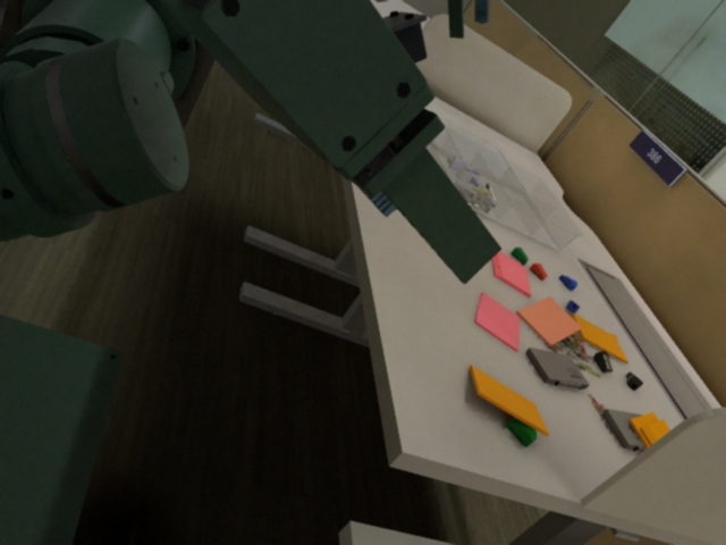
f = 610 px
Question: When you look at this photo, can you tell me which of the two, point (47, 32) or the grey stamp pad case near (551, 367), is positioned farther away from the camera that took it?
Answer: the grey stamp pad case near (551, 367)

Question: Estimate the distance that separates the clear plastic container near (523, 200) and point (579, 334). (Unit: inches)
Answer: 16.2 inches

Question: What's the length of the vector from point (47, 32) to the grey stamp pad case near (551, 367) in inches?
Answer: 29.5 inches

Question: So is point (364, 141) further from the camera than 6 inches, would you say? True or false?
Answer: true

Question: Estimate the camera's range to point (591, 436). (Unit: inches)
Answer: 32.5 inches

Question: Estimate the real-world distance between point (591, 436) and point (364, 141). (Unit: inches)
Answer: 29.1 inches

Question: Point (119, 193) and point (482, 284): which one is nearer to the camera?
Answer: point (119, 193)

